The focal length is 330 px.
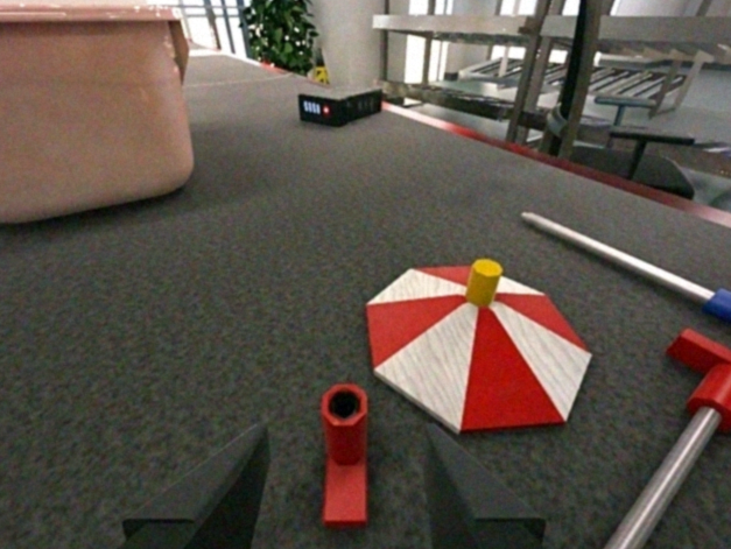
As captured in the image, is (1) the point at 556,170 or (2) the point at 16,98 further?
(1) the point at 556,170

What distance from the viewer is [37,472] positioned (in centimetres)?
13.0

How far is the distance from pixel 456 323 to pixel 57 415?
18.7 cm

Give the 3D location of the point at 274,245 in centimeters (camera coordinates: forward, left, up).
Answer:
(25.9, 7.1, 2.3)

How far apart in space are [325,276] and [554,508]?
0.166m

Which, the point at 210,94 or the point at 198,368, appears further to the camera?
the point at 210,94

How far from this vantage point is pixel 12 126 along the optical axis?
0.231 m

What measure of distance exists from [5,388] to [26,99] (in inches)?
7.68

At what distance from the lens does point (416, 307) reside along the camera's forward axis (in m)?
0.180

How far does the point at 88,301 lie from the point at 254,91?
720 mm

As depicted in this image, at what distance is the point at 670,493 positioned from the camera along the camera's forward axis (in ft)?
0.383

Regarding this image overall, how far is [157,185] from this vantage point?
306 millimetres

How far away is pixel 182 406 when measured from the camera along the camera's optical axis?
6.01 inches

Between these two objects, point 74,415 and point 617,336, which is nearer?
point 74,415

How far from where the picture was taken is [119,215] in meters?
0.298

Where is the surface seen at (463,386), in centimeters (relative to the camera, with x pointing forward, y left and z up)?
(14.8, -4.3, -5.0)

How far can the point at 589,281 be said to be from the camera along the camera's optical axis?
0.736ft

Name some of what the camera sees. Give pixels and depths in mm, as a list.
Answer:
- office chair [566,131]: 1289 mm
- pole [724,300]: 190 mm
- red t-shaped bar [343,507]: 114 mm
- canopy [483,323]: 161 mm
